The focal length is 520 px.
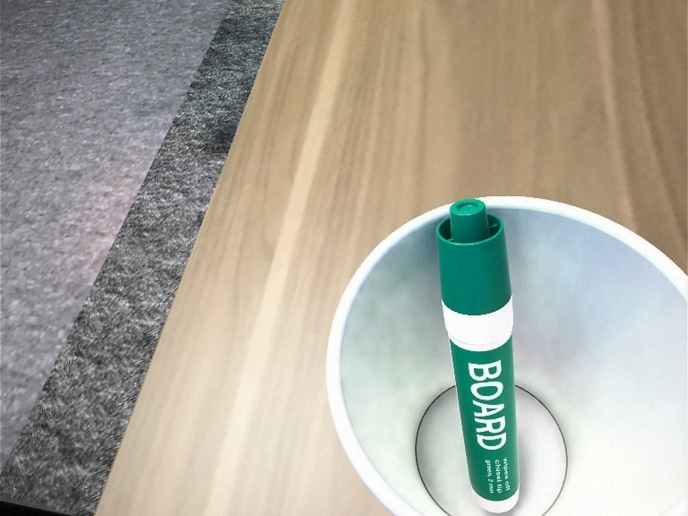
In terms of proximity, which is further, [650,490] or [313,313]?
[313,313]

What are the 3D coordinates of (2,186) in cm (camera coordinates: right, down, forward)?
(-100.0, -20.8, 152.7)

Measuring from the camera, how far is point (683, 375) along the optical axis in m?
0.12

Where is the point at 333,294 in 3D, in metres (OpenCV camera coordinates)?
(-0.005, 0.018, 0.263)

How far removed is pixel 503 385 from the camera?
0.15 m

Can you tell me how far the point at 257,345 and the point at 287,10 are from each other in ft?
0.93

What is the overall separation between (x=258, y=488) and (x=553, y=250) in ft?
0.51

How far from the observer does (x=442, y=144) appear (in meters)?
0.30

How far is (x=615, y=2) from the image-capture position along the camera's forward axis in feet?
1.13

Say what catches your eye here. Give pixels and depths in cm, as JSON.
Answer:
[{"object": "green marker", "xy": [493, 445], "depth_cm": 16.6}]

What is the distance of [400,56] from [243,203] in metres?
0.15

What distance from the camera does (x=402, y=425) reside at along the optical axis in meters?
0.19

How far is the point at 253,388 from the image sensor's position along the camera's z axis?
0.24 m

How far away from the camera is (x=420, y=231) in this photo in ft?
0.47

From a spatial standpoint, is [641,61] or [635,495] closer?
[635,495]

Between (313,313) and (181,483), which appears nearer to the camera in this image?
(181,483)

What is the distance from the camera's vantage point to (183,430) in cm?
23.9

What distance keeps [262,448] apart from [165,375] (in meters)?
0.06
